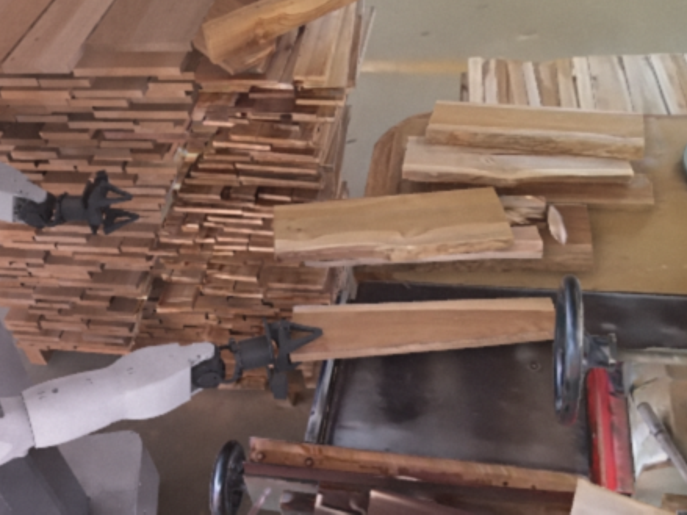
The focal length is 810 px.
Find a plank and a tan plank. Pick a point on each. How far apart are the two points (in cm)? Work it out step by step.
Plank: pixel (374, 230), depth ≈ 165.1 cm
Tan plank: pixel (628, 143), depth ≈ 175.0 cm
Offset across the image ≈ 58.9 cm
Depth offset = 175.0 - 165.1 = 9.9 cm
Straight-line distance = sqrt(offset across the image^2 + depth offset^2) = sqrt(58.9^2 + 9.9^2) = 59.7 cm
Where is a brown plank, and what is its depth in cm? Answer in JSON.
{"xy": [445, 332], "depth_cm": 145.6}
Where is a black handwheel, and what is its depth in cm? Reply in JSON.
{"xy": [576, 348], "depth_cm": 110.3}
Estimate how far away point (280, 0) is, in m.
1.618
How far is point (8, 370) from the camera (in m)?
1.665
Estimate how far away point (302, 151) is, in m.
1.852
